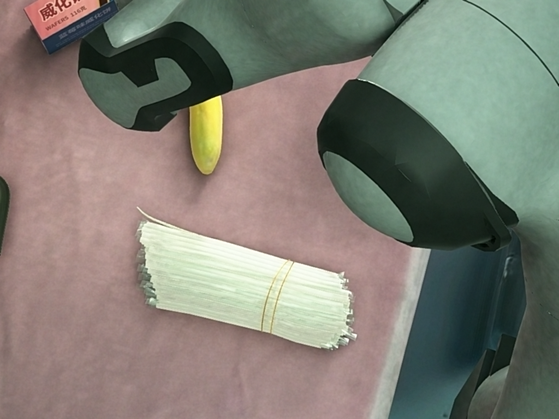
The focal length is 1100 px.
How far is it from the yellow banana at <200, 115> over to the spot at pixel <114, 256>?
7.4 inches
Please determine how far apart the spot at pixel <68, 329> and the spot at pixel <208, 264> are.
7.0 inches
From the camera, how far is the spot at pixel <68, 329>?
48.0 inches
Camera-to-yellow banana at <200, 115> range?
49.5 inches
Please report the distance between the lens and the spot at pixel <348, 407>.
46.2 inches
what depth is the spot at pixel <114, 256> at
49.0 inches
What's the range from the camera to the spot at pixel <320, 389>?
46.6 inches
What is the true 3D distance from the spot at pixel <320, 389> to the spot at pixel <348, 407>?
1.4 inches
